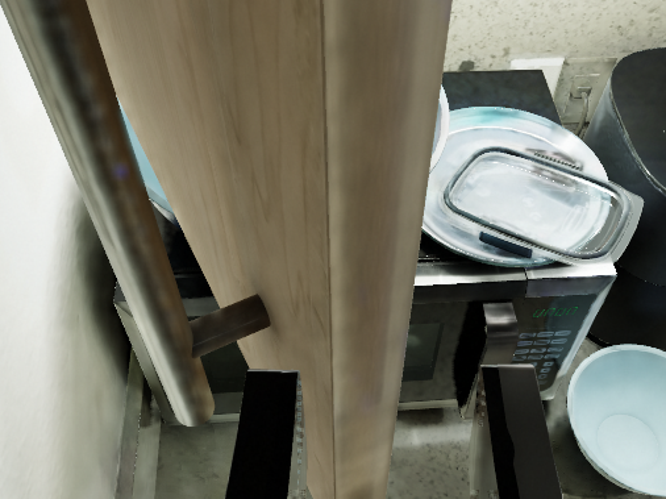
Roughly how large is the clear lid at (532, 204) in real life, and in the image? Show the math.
Physical size ~ 18.6 cm
Endpoints: (450, 176), (630, 239)
Apparent size = sqrt((630 - 450)**2 + (239 - 176)**2) = 191 px
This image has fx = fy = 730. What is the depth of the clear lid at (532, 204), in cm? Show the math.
Distance = focal length * physical size / apparent size = 730 * 18.6 / 191 = 71.1 cm
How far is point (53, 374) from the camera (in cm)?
57.9
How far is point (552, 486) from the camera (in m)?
0.085
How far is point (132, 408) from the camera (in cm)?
79.0
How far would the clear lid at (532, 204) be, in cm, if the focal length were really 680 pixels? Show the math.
Distance = focal length * physical size / apparent size = 680 * 18.6 / 191 = 66.2 cm
